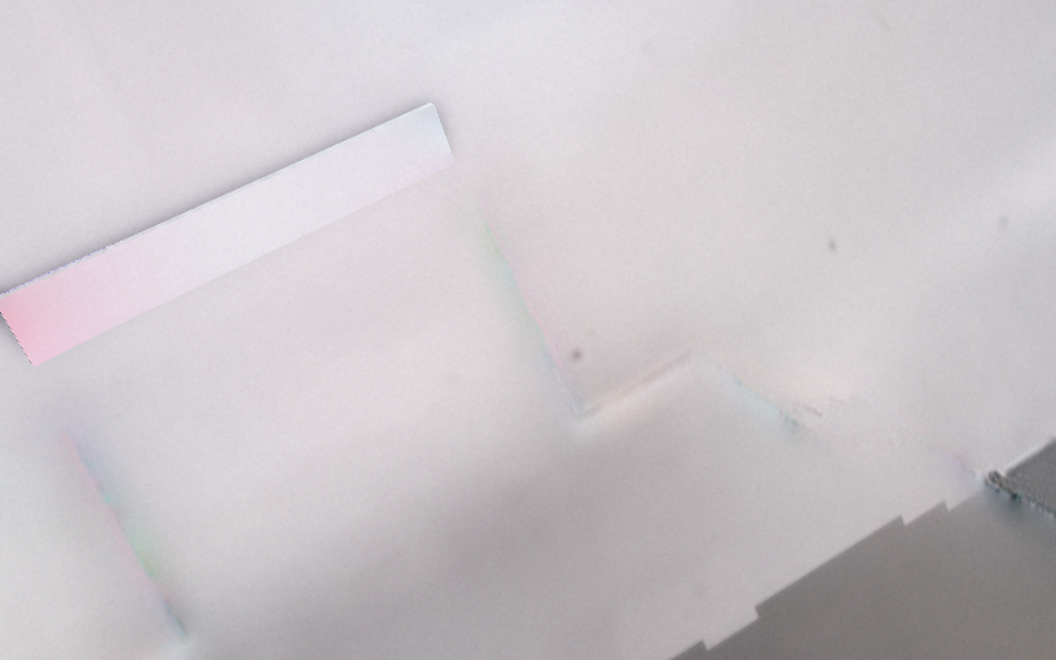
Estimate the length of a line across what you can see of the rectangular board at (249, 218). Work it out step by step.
Physical size ≈ 25.0 cm
Edge pixels: (12, 332), (441, 126)
Size in the image = sqrt((441 - 12)^2 + (332 - 126)^2) = 476 px
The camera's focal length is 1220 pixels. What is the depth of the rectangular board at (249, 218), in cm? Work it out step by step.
Distance from the camera = focal length * physical size / size in the image = 1220 * 25.0 / 476 = 64.1 cm
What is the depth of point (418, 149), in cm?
68.0
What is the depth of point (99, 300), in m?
0.631
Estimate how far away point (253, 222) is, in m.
0.653
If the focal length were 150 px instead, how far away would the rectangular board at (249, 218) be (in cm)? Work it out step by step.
Distance from the camera = focal length * physical size / size in the image = 150 * 25.0 / 476 = 7.9 cm
